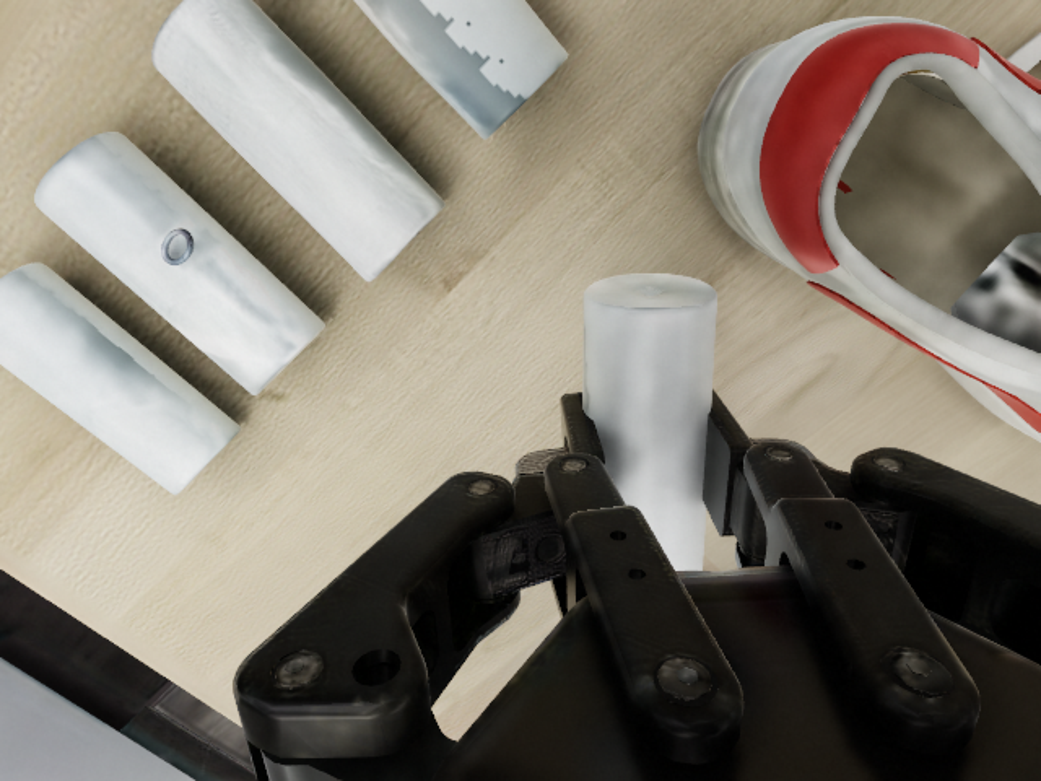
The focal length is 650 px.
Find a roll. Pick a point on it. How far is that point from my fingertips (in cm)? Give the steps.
Where the fingertips would meet: pixel (631, 422), depth ≈ 17.2 cm
Roll: pixel (238, 100), depth ≈ 16.8 cm
Ahead = object depth − fingertip depth = 16.8 − 17.2 = -0.4 cm
Right of the fingertips ≈ -10.3 cm
Down from the fingertips ≈ -8.4 cm
Distance = √(ahead² + right² + down²) = √((-0.4)² + (-10.3)² + (-8.4)²) = 13.3 cm
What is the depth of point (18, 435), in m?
0.236
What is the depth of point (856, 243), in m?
0.194
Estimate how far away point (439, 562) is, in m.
0.103
